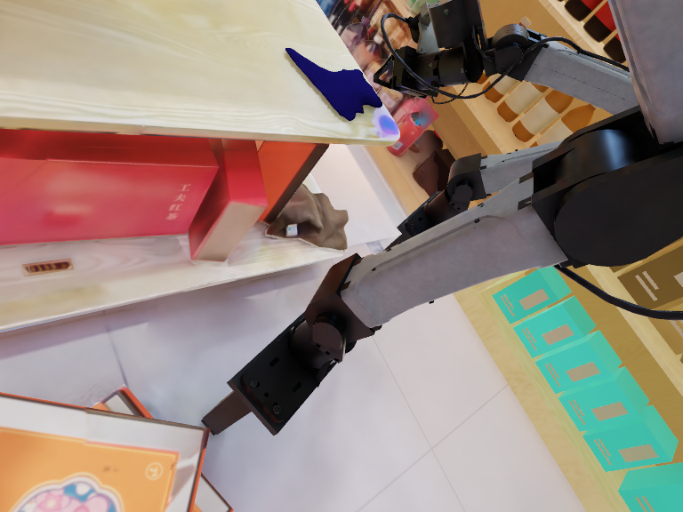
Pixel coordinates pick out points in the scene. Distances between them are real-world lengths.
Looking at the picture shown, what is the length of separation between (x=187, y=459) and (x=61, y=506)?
0.137 metres

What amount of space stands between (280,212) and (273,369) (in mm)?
523

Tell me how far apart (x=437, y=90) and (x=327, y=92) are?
0.204m

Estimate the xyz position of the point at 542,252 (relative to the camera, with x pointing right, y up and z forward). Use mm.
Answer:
(144, 2, 289)

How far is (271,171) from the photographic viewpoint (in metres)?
0.848

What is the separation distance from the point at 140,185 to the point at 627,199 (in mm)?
649

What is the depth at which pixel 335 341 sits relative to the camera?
0.417 metres

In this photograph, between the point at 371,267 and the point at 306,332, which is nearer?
the point at 371,267

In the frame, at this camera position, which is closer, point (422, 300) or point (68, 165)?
point (422, 300)

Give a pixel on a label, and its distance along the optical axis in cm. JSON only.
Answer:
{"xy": [56, 263], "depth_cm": 66.4}

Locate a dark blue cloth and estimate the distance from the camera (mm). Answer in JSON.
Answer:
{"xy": [337, 84], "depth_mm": 742}

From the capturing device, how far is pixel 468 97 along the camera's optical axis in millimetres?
609

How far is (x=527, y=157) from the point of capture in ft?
2.308

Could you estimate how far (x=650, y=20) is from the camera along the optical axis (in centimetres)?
20.3

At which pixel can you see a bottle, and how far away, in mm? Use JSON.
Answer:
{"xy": [531, 127], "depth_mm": 1273}

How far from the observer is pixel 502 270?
319mm

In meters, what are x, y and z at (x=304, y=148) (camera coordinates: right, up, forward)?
(-0.073, 0.211, 0.798)

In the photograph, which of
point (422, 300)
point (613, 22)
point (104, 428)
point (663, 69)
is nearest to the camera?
point (663, 69)

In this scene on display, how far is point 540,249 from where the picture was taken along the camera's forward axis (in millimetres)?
288

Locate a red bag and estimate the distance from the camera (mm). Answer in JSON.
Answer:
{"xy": [413, 121], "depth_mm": 1474}

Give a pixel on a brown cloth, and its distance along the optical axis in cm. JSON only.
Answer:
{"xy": [313, 227], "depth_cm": 99.5}

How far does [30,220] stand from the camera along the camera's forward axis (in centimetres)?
62.1
